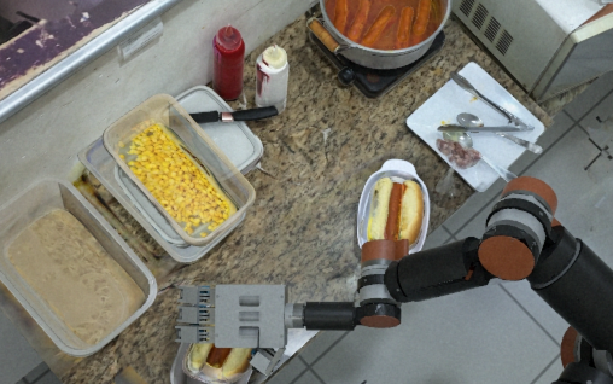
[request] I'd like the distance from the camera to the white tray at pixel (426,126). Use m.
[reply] 1.92
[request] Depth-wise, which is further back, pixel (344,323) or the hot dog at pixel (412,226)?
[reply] hot dog at pixel (412,226)
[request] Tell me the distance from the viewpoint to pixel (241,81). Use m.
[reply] 1.87
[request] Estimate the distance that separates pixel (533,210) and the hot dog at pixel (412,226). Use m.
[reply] 0.44
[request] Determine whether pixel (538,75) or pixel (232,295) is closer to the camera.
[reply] pixel (232,295)
